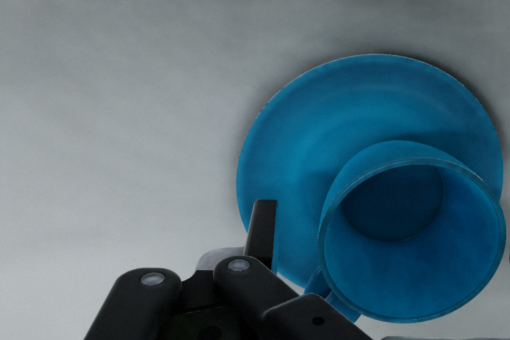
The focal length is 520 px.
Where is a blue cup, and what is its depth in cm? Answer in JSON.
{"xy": [420, 209], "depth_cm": 19.8}
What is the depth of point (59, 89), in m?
0.186
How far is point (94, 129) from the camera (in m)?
0.193
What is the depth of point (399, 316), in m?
0.173
